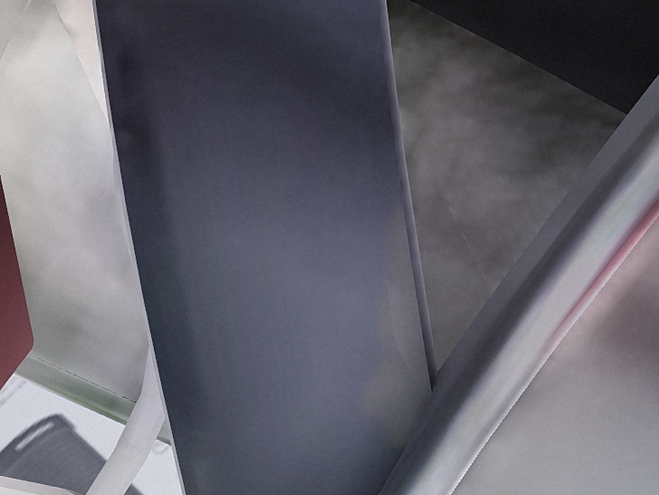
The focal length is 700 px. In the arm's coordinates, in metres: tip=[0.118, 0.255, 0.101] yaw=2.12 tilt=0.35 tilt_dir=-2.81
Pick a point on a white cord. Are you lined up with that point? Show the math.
White cord: at (145, 431)
Where the gripper would land: (333, 230)
Gap right in the picture: about -0.044 m
Gap up in the picture: about -0.055 m
Picture right, in the arm's axes = (cos(yaw), sin(yaw)) = (cos(2.12), sin(2.12)) = (-0.522, 0.853)
Picture up, in the arm's axes = (-sin(yaw), cos(yaw)) = (-0.853, -0.522)
Move = gap right * picture right + gap up * picture up = -0.044 * (-0.522, 0.853) + (-0.055) * (-0.853, -0.522) = (0.070, -0.009) m
New position = tip + move = (0.118, 0.255) + (0.070, -0.009) = (0.188, 0.246) m
Distance to move = sqrt(0.070^2 + (-0.009)^2) = 0.071 m
Lined up (within 0.02 m)? 0.071 >= 0.02, so no
